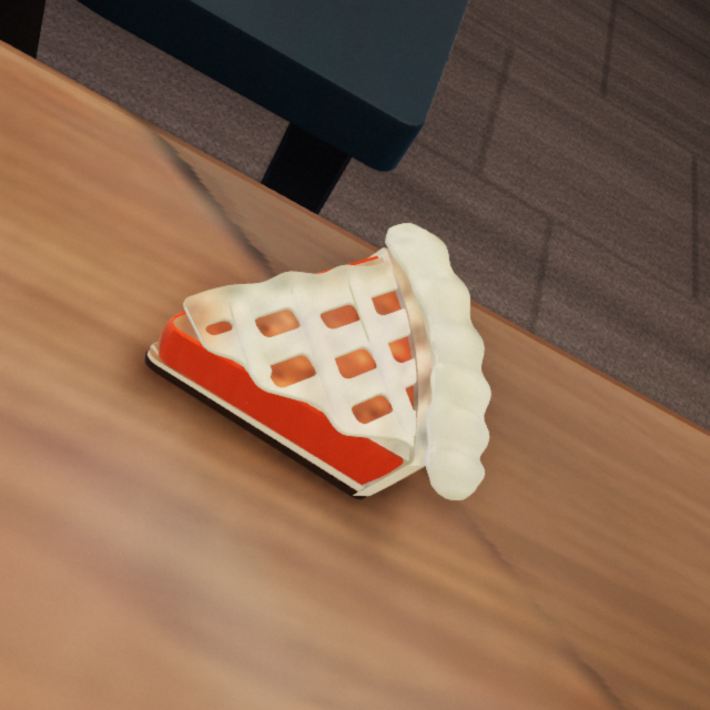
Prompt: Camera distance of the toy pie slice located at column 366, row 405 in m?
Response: 0.172

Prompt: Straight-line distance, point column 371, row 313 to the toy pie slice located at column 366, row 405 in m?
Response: 0.022

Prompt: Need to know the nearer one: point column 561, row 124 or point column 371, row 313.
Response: point column 371, row 313

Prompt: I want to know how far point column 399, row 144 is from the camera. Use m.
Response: 0.267

